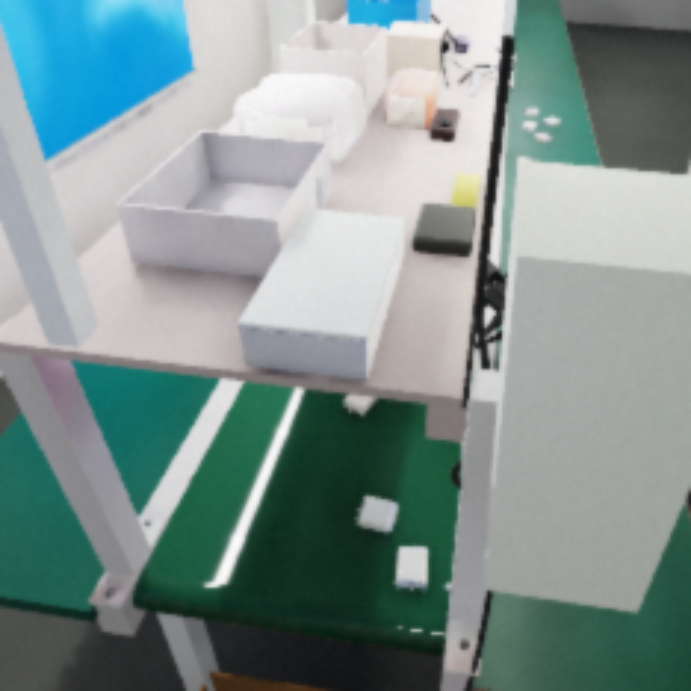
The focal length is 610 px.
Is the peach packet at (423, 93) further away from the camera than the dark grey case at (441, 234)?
yes
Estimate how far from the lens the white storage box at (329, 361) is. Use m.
0.547 m
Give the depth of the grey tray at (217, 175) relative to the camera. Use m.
0.827 m
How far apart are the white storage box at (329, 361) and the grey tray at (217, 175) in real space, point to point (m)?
0.403 m
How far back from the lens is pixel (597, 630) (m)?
0.802 m
